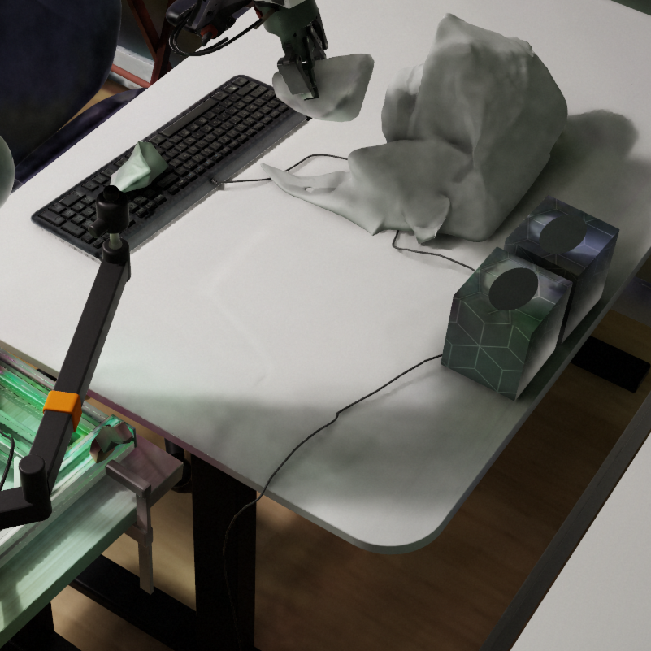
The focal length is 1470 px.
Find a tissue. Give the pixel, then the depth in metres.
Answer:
(345, 101), 1.962 metres

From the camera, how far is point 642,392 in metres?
2.871

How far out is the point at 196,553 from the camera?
220.2 cm

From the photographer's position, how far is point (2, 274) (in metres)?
2.011

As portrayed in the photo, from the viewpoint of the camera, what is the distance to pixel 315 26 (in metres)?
1.990

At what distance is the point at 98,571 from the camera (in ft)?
8.191

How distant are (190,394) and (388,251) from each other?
14.94 inches

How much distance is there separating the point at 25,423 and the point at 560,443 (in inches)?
49.05

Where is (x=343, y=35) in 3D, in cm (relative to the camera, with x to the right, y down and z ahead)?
(3.0, -48.0, 243.4)

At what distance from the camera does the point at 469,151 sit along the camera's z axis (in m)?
2.086

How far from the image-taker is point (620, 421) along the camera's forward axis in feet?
9.240

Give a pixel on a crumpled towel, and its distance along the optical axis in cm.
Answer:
(455, 145), 209.3 cm

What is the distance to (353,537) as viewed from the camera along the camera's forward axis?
68.22 inches

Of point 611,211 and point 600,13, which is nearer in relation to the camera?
point 611,211

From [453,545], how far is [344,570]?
0.660ft

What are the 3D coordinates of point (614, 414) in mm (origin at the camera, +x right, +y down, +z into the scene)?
(557, 172, 2827)

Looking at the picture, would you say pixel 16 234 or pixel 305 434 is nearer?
pixel 305 434

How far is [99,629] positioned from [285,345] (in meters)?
0.770

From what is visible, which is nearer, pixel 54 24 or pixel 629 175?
pixel 629 175
